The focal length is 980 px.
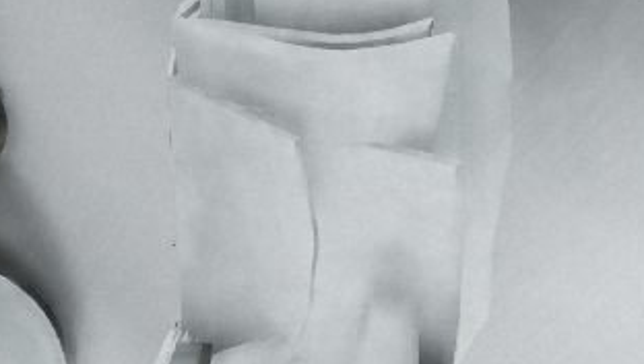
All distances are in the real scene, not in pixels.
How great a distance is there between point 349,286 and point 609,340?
0.806ft

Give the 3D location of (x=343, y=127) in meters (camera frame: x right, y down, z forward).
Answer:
(0.003, -0.008, 0.147)

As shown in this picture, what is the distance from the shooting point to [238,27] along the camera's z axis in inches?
5.92

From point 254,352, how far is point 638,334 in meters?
0.24

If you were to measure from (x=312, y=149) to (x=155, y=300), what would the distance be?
0.36 metres

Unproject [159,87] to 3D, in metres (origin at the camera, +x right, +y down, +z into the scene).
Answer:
(-0.073, -0.042, 0.432)

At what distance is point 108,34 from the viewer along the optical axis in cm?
43.4

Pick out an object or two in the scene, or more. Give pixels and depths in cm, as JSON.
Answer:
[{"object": "white towel", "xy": [401, 1], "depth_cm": 14.5}]

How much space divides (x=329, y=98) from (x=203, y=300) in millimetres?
49

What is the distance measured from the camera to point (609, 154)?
0.34 meters

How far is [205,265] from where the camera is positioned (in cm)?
16.9

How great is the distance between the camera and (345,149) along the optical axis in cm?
14.8

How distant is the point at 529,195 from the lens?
0.36 meters

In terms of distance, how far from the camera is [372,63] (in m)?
0.14

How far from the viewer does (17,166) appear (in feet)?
1.67
